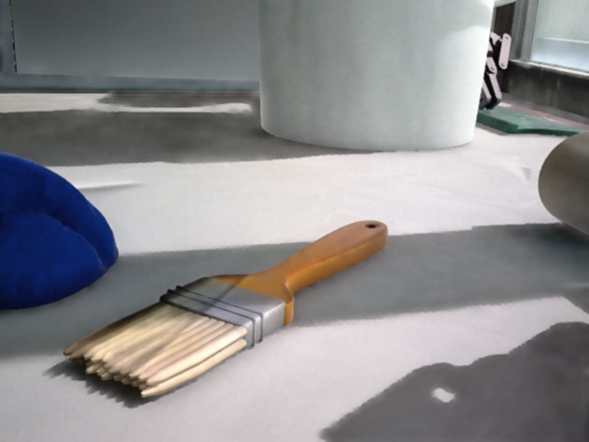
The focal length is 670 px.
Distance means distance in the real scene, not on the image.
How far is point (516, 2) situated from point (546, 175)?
721 mm

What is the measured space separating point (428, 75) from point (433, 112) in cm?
3.3

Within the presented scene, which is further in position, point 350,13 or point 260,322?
point 350,13

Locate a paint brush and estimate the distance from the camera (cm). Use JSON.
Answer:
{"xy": [168, 326], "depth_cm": 23.4}

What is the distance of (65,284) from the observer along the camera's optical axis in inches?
10.69

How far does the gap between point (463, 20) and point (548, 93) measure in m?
0.408

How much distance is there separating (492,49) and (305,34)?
1.181 ft

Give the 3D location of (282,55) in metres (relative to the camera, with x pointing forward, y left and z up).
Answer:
(0.588, 0.011, 0.145)

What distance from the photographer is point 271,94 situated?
0.616 meters

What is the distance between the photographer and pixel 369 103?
1.849 feet

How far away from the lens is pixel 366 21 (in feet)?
1.775

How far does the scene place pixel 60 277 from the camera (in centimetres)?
27.0

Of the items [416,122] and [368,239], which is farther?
[416,122]

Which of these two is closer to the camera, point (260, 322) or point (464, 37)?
point (260, 322)

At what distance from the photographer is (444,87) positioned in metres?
0.572

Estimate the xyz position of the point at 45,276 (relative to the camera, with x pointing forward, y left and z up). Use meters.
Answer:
(0.266, 0.099, -0.022)

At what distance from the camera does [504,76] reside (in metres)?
1.041

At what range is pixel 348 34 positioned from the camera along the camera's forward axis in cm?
54.7
